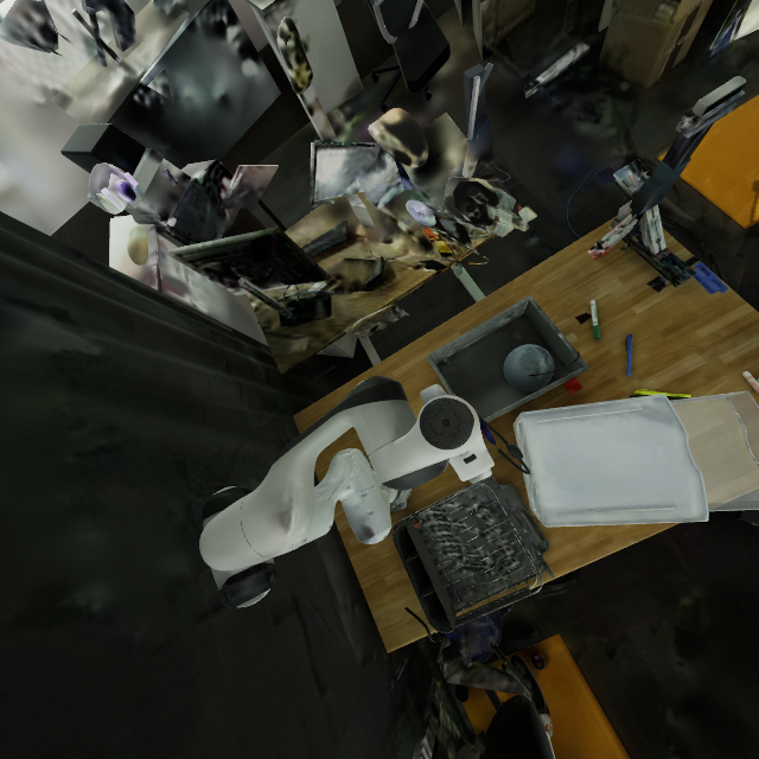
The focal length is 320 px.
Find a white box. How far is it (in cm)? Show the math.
Position in the image: (669, 476)
Edges: (635, 397), (640, 523)
Size in pixels = √((640 - 635)² + (523 - 397)²) = 126 px
Physical size ≈ 27.7 cm
Depth = focal length × physical size / size in pixels = 320 × 27.7 / 126 = 70.3 cm
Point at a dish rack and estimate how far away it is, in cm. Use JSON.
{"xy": [407, 541], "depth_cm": 105.5}
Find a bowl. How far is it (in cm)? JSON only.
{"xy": [523, 361], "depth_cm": 101.8}
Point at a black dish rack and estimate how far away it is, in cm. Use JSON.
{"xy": [492, 607], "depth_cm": 90.2}
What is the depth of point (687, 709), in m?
1.325
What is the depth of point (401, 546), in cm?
100.3
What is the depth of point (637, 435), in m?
0.719
